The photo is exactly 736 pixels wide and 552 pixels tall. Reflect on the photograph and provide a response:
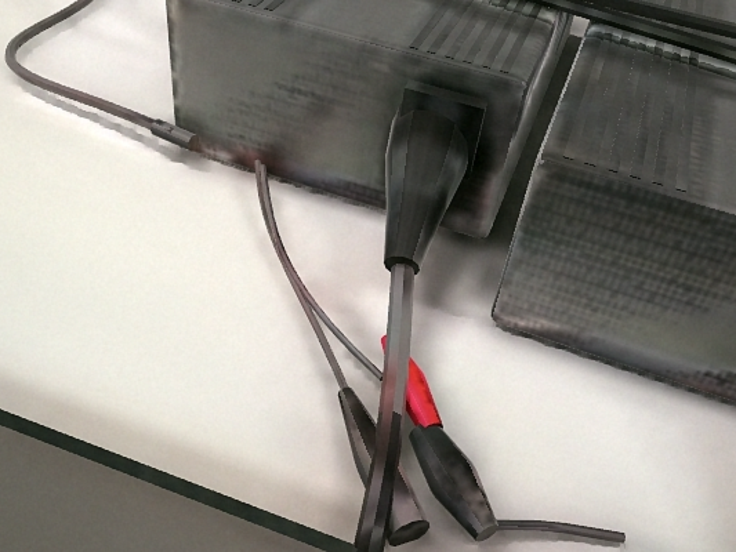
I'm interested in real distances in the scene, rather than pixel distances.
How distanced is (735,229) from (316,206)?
0.426 ft

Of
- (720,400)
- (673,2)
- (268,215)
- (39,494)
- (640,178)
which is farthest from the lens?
(673,2)

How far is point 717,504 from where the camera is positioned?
0.183m

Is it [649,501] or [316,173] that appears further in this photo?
[316,173]

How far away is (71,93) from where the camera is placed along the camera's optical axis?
275mm

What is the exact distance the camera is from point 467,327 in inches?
8.64

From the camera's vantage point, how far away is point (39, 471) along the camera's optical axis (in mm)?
157

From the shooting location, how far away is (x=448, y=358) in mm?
210

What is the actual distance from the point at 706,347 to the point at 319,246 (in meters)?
0.115

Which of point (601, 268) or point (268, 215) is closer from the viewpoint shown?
point (601, 268)

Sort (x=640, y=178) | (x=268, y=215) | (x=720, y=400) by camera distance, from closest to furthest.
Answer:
(x=640, y=178) → (x=720, y=400) → (x=268, y=215)

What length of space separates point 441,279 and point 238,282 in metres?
0.061

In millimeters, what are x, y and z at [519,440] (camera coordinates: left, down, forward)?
(-38, 42, 192)

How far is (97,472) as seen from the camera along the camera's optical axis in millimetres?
158

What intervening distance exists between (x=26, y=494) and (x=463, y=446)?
0.098 m

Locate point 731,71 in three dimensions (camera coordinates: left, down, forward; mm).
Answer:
(-111, -62, 230)

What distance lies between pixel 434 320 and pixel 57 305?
105 mm

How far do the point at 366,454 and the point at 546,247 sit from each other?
0.071 meters

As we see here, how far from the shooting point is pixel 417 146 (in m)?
0.214

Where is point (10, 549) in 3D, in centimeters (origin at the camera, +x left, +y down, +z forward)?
(6.8, 5.2, 14.7)

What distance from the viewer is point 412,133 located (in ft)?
0.710

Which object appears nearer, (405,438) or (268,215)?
(405,438)

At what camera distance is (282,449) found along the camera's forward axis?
18.3cm
